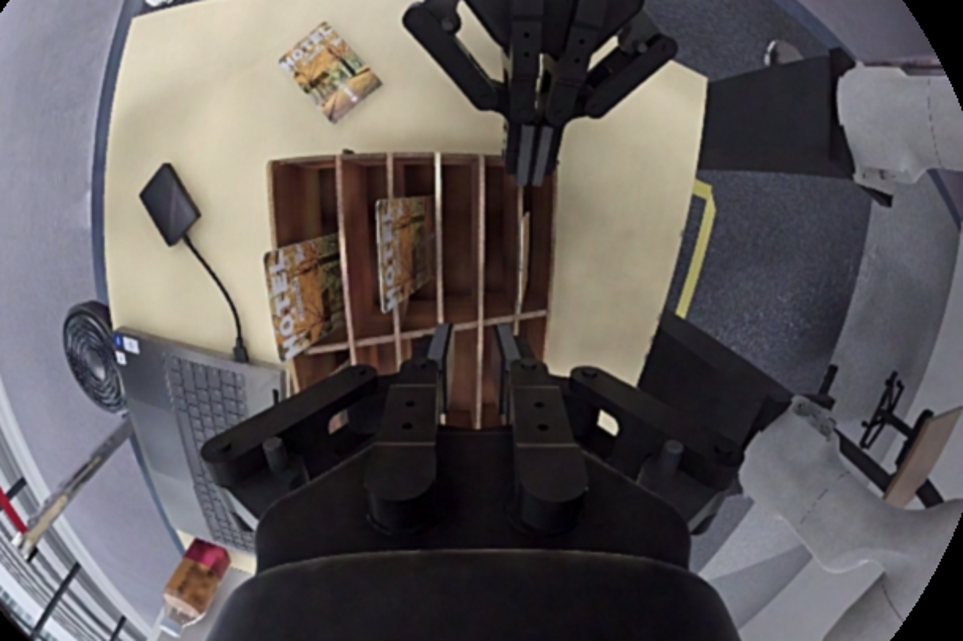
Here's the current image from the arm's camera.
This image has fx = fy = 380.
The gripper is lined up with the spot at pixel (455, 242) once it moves 1 cm left and 3 cm up.
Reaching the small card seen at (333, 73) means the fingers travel 11 cm left, 17 cm up and 16 cm forward.
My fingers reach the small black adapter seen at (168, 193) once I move 28 cm left, 8 cm up and 14 cm forward.
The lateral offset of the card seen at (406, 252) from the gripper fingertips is 4 cm left.
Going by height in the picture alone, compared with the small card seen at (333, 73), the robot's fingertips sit lower.
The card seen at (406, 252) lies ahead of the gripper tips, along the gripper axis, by 6 cm.
